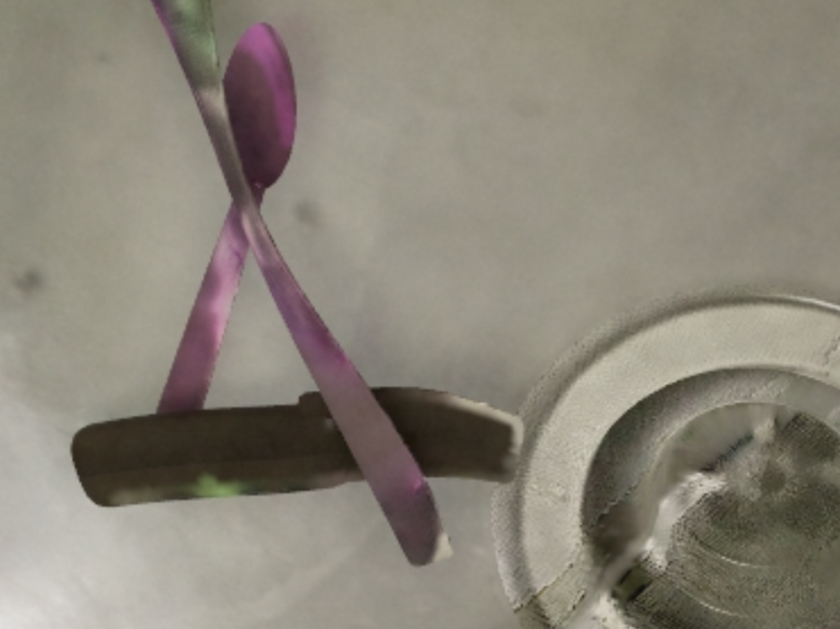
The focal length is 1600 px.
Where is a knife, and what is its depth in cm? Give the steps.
Location: (227, 442)
Endpoints: (209, 409), (221, 497)
Size in pixels = √((221 - 209)² + (497 - 409)²) = 89 px
Physical size ≈ 2.2 cm
Distance from the camera = focal length · physical size / size in pixels = 1600 · 2.2 / 89 = 39.6 cm
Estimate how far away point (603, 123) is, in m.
0.345
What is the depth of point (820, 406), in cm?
38.0
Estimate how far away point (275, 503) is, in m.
0.403
